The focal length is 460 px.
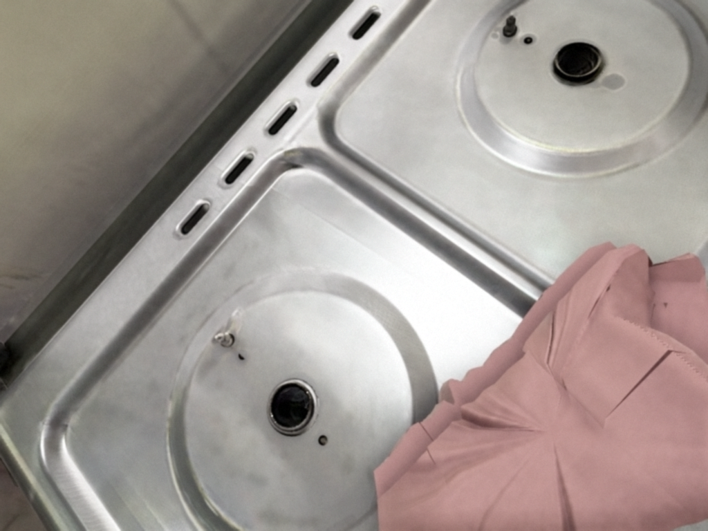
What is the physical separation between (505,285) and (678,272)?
0.073 m

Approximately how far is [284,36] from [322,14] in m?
0.030

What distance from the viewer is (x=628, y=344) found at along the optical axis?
14.6 cm

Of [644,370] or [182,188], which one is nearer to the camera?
[644,370]

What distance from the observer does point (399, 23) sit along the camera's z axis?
294 millimetres

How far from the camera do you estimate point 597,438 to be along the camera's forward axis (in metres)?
0.146

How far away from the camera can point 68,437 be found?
269 mm

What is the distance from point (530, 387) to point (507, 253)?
91 mm

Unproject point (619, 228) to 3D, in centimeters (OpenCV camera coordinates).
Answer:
(13.4, -1.9, 23.2)

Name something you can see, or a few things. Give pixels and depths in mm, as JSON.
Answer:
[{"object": "steel gas stove", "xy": [325, 159], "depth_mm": 275}]

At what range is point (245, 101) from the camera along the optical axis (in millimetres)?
310

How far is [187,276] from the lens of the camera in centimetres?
28.0

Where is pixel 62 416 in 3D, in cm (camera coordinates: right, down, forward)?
(-17.1, 8.9, 27.1)

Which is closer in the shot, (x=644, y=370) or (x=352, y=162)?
(x=644, y=370)

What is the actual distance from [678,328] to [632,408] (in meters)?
0.058

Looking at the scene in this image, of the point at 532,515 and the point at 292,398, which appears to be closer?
the point at 532,515

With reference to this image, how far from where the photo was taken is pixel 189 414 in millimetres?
253

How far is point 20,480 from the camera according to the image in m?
0.260
